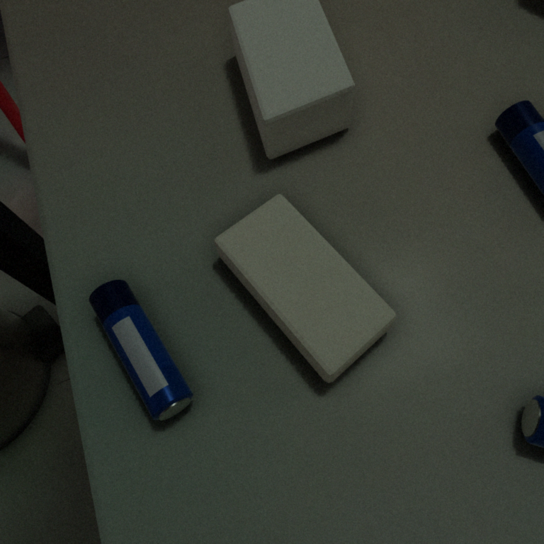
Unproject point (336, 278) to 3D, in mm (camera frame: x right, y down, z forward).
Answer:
(21, 2, 145)

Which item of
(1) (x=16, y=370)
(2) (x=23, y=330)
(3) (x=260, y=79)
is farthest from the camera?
(2) (x=23, y=330)

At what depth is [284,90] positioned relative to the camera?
167 millimetres

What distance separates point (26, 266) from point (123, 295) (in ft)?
1.45

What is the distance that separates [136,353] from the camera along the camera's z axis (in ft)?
0.46

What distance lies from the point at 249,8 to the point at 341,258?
0.385 feet

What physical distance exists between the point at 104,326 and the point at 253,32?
0.13 m

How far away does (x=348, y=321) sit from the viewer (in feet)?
0.46

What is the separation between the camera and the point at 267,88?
16.8 cm

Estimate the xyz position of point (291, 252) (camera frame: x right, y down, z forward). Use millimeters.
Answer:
(7, -7, 150)

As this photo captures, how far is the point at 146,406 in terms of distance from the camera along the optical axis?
0.14m

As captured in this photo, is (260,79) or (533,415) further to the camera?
(260,79)

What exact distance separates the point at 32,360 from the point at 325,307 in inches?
26.46

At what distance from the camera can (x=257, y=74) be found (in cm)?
17.1

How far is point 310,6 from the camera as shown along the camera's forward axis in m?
0.18

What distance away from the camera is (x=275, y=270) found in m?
0.15

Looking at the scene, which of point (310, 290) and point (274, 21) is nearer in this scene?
point (310, 290)
